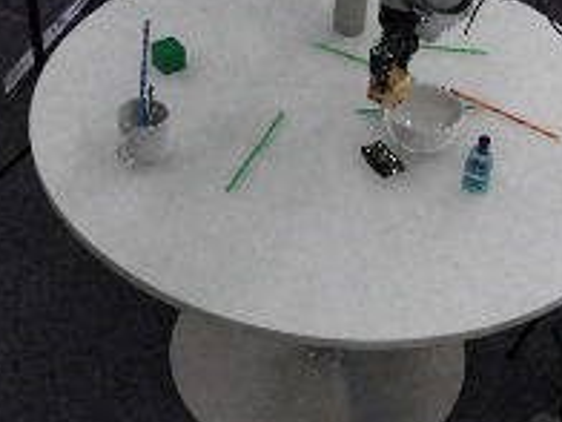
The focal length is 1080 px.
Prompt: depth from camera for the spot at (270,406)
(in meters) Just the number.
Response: 2.48

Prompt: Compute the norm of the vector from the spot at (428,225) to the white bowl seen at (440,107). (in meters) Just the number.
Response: 0.29

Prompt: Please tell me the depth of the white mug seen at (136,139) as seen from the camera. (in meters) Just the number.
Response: 1.91

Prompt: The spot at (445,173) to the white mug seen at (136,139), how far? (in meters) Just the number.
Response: 0.56

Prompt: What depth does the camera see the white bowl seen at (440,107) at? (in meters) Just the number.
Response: 2.07

